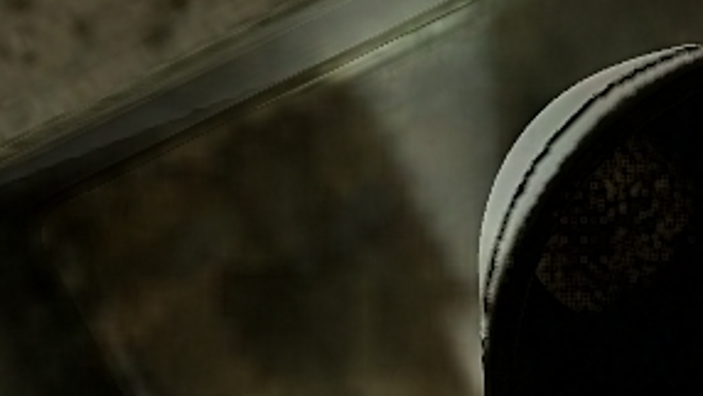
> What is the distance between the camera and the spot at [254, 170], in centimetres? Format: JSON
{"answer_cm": 30.7}
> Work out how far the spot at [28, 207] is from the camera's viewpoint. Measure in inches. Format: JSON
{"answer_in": 11.7}
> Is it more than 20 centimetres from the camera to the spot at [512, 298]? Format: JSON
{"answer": false}
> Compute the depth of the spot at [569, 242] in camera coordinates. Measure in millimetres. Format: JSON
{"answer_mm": 294}
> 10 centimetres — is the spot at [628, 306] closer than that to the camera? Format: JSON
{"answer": false}
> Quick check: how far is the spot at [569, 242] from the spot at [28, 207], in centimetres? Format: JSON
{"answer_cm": 13.7}
